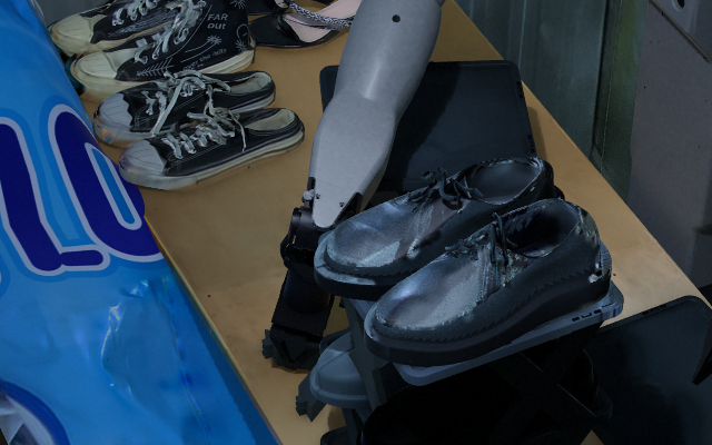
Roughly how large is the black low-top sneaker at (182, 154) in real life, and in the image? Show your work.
Physical size: about 26.2 cm
Edge pixels: (123, 178), (293, 111)
Size in pixels = sqrt((293 - 123)^2 + (178 - 111)^2) = 183 px
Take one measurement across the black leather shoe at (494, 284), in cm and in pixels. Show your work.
Physical size: about 28.2 cm
Edge pixels: (365, 344), (599, 236)
Size in pixels = sqrt((599 - 365)^2 + (344 - 236)^2) = 258 px
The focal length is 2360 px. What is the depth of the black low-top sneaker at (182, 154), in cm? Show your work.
Distance = focal length * physical size / size in pixels = 2360 * 26.2 / 183 = 337.9 cm
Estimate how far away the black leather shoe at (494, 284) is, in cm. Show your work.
Distance = focal length * physical size / size in pixels = 2360 * 28.2 / 258 = 258.0 cm
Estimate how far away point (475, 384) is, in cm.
261.5
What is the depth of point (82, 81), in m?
3.345
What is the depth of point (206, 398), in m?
3.055
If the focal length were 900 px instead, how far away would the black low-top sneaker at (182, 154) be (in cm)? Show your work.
Distance = focal length * physical size / size in pixels = 900 * 26.2 / 183 = 128.9 cm
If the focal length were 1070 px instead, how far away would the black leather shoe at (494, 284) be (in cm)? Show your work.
Distance = focal length * physical size / size in pixels = 1070 * 28.2 / 258 = 117.0 cm
